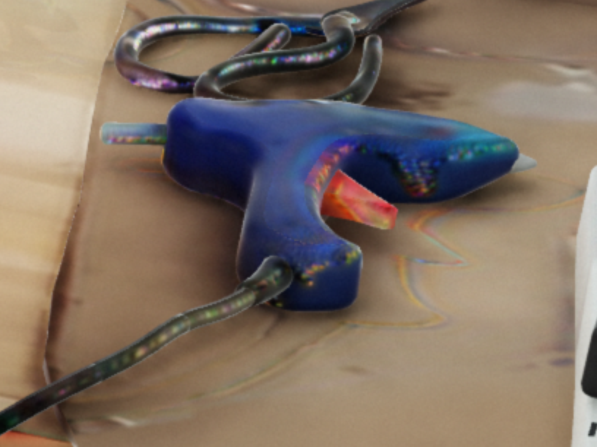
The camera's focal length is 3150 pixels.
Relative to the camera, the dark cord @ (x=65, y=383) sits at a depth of 85.1 cm.
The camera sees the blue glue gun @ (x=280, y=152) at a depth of 97.5 cm.
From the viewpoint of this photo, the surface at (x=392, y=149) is 100.0 cm away.
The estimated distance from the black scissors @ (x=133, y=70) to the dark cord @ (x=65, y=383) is 22.9 cm.
